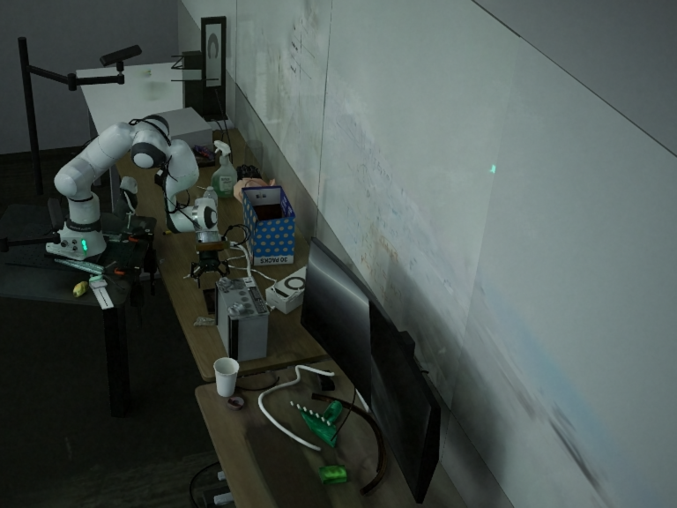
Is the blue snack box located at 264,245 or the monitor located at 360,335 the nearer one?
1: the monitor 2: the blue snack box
1
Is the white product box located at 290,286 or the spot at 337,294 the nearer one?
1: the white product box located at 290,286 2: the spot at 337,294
2
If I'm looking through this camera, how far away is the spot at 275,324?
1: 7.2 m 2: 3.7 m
2
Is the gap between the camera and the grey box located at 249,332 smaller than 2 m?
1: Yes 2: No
2
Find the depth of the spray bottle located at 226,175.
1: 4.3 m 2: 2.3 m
1
